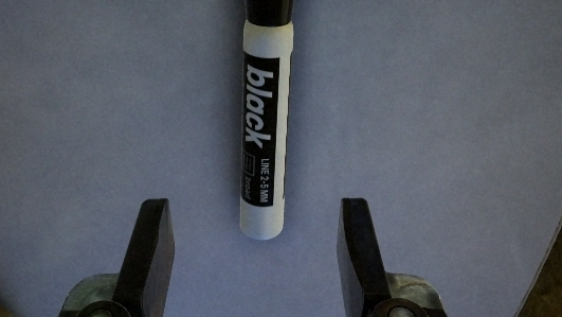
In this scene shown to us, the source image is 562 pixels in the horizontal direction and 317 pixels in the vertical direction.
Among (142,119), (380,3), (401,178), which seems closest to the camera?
(380,3)

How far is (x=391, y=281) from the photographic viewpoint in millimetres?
128

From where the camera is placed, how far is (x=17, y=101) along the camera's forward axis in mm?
203

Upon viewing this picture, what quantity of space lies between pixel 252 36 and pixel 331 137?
0.06 metres

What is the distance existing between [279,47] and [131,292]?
3.72 inches

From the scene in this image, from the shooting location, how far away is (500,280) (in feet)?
0.89

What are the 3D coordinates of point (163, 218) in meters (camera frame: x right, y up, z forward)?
(-0.032, -0.016, 0.144)

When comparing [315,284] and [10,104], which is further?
[315,284]

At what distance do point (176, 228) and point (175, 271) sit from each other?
0.03 meters

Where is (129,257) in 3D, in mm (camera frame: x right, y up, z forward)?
(-37, -24, 128)

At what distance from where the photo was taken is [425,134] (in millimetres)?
220

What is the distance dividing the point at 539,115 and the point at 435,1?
0.223 feet

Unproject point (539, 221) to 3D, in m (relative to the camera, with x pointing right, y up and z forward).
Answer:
(0.118, -0.028, 0.250)

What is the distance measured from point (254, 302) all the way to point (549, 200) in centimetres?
14.6

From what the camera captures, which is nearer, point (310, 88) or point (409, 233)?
point (310, 88)

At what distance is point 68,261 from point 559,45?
0.23m

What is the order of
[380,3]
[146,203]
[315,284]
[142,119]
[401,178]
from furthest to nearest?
[315,284] > [401,178] > [142,119] > [380,3] > [146,203]

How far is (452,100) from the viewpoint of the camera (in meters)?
0.21

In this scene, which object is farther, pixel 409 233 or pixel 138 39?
pixel 409 233

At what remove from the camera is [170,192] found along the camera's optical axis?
23.1cm

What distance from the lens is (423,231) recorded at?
9.84 inches

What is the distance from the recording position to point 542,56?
0.20 metres

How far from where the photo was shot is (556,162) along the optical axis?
9.12 inches
